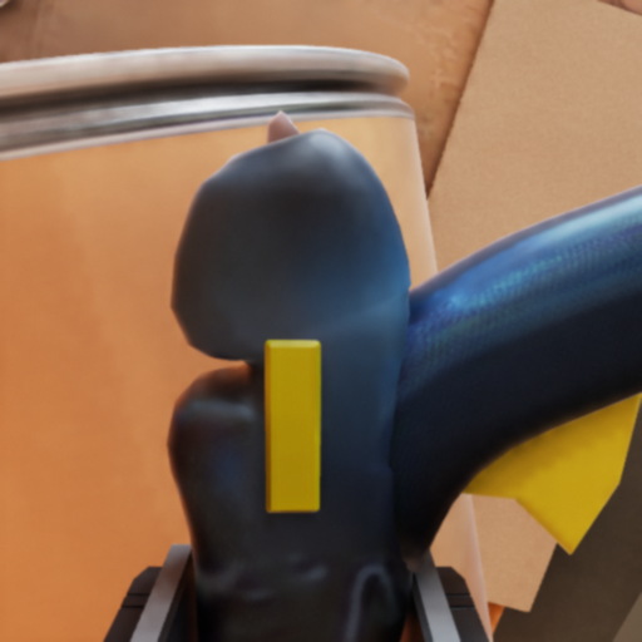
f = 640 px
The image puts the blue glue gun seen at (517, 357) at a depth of 12.0 centimetres.
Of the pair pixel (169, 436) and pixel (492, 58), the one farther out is pixel (492, 58).
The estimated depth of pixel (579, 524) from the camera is 13.7 centimetres.
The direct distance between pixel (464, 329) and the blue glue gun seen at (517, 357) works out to 1.2 centimetres.
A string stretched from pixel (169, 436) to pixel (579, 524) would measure 8.8 centimetres.
